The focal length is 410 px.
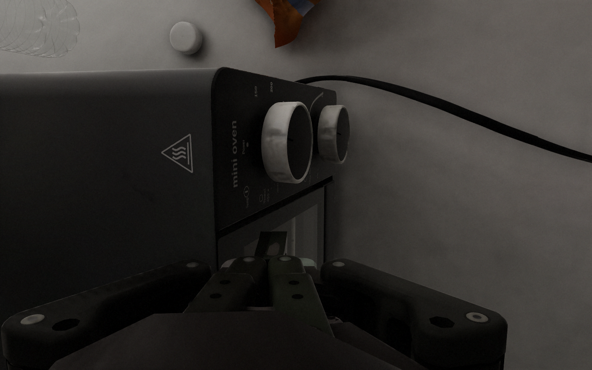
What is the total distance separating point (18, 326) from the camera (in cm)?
9.7

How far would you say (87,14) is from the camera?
39.6 centimetres

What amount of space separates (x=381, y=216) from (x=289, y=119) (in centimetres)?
19.8

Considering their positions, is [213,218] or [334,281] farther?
[213,218]

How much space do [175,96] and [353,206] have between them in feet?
0.76

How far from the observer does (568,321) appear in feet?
1.11

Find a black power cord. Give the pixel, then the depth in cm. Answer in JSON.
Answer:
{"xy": [414, 95], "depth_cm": 29.1}

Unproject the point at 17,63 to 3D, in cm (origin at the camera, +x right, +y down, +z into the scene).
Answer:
(-28.9, -12.7, 42.3)

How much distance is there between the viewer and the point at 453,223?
349mm

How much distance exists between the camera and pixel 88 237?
0.19 metres

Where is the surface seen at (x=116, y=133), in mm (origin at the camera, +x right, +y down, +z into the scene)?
(-78, -22, 176)

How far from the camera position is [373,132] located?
1.155 feet

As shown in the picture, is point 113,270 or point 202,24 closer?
point 113,270

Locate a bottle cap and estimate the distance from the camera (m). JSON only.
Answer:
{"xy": [188, 33], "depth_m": 0.363}

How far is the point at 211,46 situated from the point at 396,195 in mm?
215

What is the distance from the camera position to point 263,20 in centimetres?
35.8

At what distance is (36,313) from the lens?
0.10 m

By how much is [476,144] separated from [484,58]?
2.68 inches

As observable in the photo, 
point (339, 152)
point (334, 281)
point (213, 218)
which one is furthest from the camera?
point (339, 152)
